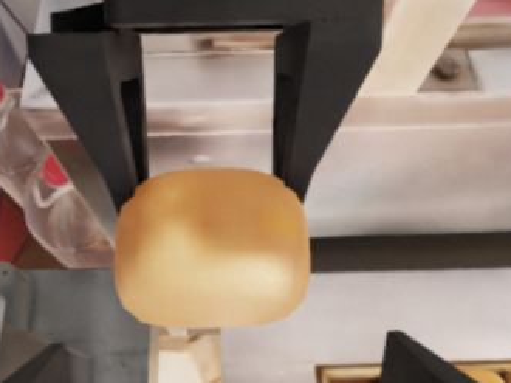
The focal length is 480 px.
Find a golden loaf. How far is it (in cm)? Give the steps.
Position in the image: (251, 248)
Edges: (114, 248), (309, 248)
Apparent span = 309 - 114 = 195 px
Actual span ≈ 5.5 cm
Distance from the camera = focal length · actual span / apparent span = 480 · 5.5 / 195 = 13.5 cm
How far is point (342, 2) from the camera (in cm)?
12.0
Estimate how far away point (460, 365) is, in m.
0.539
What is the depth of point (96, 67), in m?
0.122
